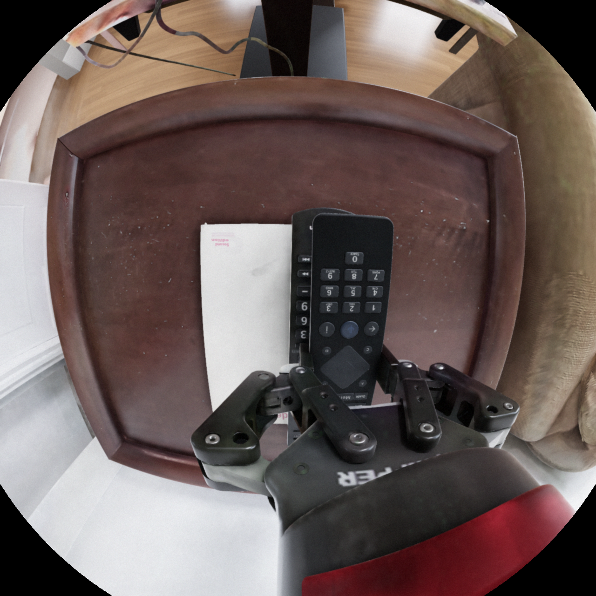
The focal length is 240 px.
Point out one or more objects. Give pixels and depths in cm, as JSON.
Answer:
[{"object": "dark grey remote", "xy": [362, 271], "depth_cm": 13.1}]

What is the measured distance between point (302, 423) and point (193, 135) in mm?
234

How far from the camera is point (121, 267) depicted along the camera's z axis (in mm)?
192

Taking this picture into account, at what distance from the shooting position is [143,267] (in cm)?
19.3

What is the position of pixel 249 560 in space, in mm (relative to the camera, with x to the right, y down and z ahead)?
(-67, 365, 187)

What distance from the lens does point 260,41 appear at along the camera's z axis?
22.3 centimetres

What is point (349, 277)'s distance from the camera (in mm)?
131

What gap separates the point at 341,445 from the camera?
0.065 metres

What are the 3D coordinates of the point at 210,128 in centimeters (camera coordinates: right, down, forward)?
(-7.7, -14.9, 16.7)

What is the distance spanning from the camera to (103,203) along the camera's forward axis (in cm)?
17.7

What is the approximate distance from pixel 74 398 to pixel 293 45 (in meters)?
1.903

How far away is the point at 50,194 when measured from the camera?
0.144m

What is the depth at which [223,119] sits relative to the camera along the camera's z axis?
0.159 metres

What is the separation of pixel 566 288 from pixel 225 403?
453mm

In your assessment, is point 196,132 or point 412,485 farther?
point 196,132

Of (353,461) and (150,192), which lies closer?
(353,461)

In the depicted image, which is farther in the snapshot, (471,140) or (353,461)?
(471,140)

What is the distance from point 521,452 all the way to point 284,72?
99.1 centimetres
